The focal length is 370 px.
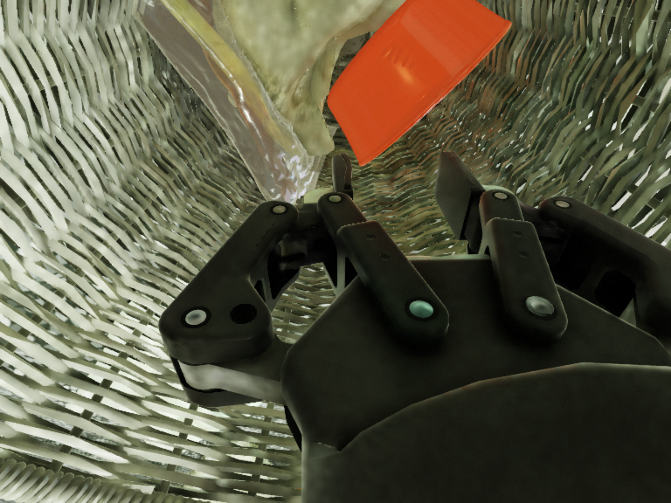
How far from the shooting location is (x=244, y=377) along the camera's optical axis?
7.9 centimetres

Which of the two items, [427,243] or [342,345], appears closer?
[342,345]

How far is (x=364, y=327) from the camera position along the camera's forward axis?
0.261ft

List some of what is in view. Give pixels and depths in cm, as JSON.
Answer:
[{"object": "red container", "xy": [397, 77], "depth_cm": 18.8}, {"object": "wicker basket", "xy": [106, 134], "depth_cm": 16.8}, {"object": "clear plastic packet", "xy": [242, 99], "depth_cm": 19.8}]

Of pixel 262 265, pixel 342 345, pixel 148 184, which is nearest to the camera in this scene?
pixel 342 345

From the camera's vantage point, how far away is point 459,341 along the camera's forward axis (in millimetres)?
77

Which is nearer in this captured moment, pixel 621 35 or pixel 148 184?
pixel 621 35

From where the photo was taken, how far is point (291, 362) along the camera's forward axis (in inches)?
2.90

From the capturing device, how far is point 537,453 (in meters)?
0.036

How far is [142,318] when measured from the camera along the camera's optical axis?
15.8 centimetres

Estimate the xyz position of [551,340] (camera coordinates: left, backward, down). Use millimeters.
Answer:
(-44, -74, 18)

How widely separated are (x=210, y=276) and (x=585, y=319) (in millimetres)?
88

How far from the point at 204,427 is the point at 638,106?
22.12 inches

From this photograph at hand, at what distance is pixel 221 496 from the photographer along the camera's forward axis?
0.139 meters

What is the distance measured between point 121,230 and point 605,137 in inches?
8.55

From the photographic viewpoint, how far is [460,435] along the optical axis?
4.0cm

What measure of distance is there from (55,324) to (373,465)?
13.6cm

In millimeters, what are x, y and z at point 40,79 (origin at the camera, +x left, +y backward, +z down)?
(108, -133, -63)
